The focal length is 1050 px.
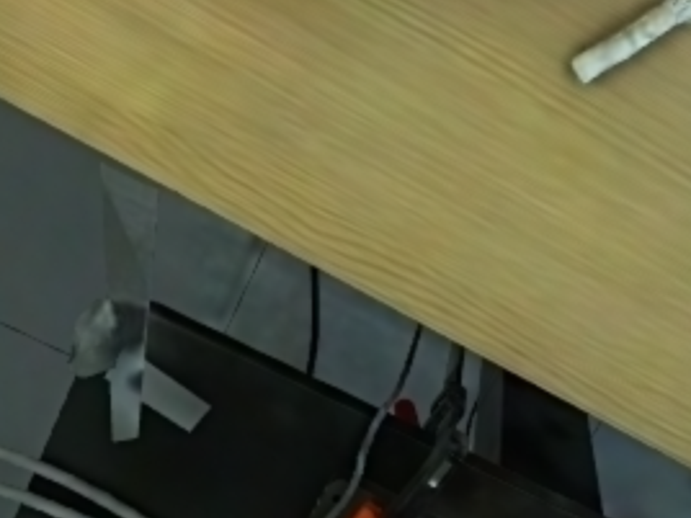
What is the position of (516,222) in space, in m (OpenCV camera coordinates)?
(0.095, -0.020, 0.576)

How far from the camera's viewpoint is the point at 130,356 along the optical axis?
600 mm

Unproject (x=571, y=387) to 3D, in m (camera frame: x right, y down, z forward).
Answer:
(0.130, 0.074, 0.594)

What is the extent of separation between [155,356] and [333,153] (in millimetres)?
148

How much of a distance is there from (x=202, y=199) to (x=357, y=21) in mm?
130

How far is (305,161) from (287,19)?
7.4 cm

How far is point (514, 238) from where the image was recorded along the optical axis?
57.9cm

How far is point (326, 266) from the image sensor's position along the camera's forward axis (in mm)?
600

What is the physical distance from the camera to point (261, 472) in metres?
0.607

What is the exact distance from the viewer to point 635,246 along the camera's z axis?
0.569m

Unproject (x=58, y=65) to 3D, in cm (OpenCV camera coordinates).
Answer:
(-14.8, -10.1, 59.6)

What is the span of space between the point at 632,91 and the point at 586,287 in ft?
0.363

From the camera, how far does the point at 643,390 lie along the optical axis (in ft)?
1.928

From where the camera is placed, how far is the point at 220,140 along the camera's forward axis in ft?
1.942

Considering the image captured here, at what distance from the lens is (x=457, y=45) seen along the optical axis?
55.9 centimetres

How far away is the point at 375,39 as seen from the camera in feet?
1.854
